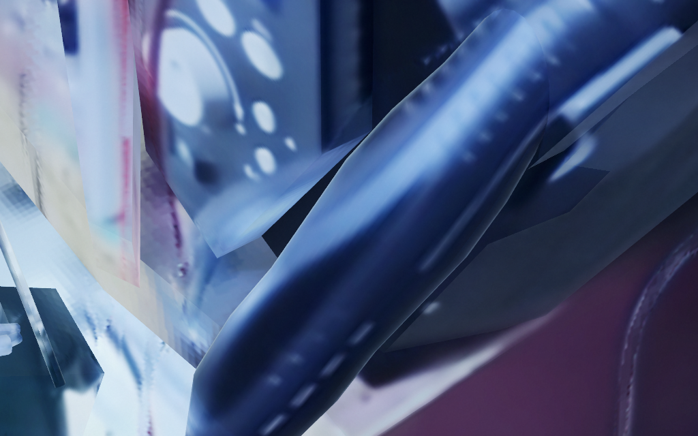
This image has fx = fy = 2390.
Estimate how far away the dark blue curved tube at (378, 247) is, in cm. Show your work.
True size ≈ 3.3 cm
Edge pixels: (320, 196), (430, 294)
Size in the image = √((430 - 320)² + (294 - 196)²) = 147 px
Depth = focal length × true size / size in the image = 2390 × 3.3 / 147 = 53.7 cm
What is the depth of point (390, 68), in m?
0.567
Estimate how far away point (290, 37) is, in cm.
57.0
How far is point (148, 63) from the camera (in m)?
0.649
